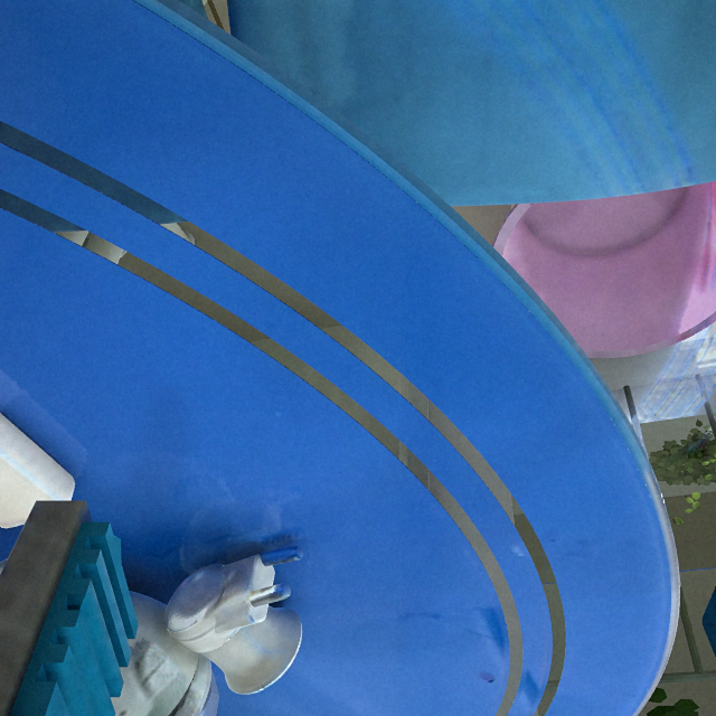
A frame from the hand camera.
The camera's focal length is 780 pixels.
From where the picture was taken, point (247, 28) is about 484 millimeters away.
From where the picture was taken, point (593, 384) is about 255 millimeters away.
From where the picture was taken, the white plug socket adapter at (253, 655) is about 338 millimeters away.
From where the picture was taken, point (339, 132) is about 195 millimeters away.
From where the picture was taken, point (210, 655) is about 336 millimeters away.
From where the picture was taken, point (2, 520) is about 303 millimeters away.
